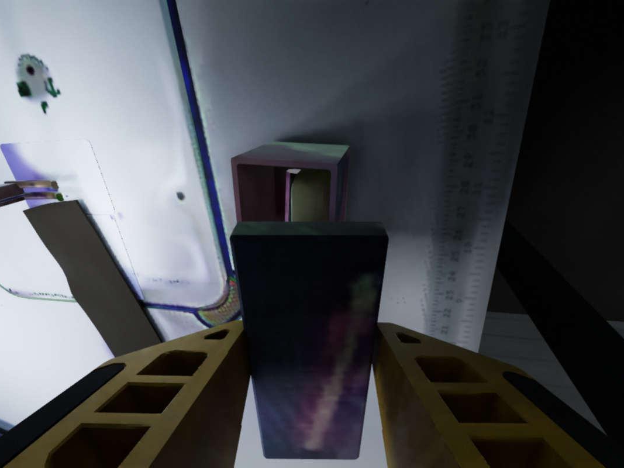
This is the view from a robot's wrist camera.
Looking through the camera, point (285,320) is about 8cm away.
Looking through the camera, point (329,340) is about 8cm away.
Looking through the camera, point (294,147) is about 11cm away.
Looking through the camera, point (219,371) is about 6cm away.
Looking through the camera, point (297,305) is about 8cm away.
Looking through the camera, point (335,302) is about 8cm away.
